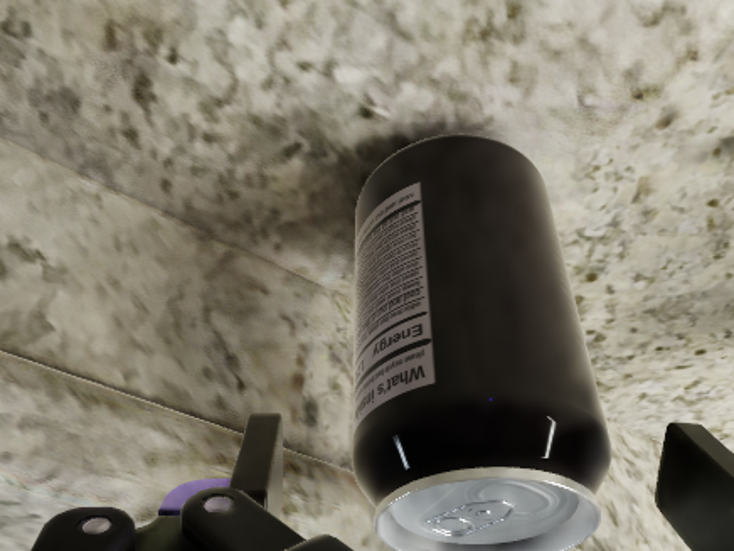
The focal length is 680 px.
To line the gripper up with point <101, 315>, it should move 10.5 cm to the left and 1.5 cm up.
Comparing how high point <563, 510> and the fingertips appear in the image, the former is lower.
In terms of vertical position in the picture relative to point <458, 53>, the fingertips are further down.
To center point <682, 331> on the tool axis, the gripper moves 12.1 cm to the right and 1.3 cm down.
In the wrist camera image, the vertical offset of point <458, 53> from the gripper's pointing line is 9.4 cm up.
